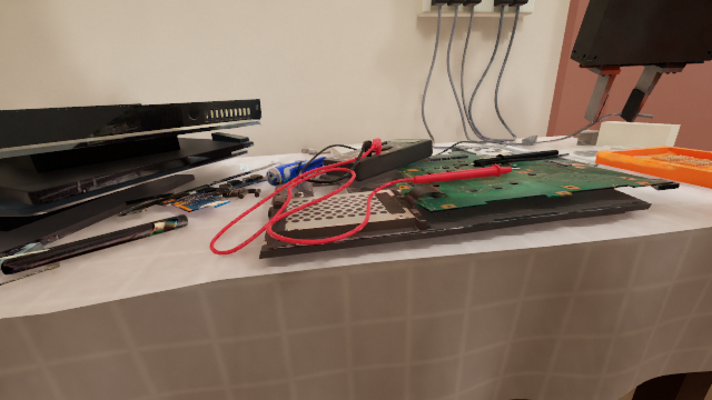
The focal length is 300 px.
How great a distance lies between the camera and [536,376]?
266 millimetres

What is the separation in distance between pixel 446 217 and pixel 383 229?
0.176 ft

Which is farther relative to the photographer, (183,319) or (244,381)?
(244,381)

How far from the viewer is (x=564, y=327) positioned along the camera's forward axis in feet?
0.795

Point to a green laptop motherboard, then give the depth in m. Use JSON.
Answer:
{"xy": [475, 190], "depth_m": 0.249}

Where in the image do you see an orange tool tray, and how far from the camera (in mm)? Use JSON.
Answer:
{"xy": [689, 175], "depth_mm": 316}

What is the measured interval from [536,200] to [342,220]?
0.559 feet

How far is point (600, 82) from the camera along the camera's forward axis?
0.444 meters

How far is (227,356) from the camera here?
0.204 metres

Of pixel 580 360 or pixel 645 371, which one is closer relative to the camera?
pixel 580 360

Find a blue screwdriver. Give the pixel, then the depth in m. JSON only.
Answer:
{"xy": [286, 171], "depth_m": 0.330}

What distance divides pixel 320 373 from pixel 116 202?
0.870ft

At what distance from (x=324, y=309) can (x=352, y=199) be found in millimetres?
92

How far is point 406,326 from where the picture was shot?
0.713ft

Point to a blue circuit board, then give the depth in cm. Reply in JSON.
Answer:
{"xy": [180, 201], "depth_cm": 30.4}

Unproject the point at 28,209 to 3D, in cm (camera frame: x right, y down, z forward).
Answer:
(-22.8, 0.7, 20.9)

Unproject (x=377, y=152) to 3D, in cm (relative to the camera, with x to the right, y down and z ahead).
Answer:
(2.4, -5.2, 33.1)

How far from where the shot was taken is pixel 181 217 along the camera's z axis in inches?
10.02

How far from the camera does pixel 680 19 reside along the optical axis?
37.1 cm

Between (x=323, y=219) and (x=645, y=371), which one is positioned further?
(x=645, y=371)

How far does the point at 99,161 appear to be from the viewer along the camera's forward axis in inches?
11.36
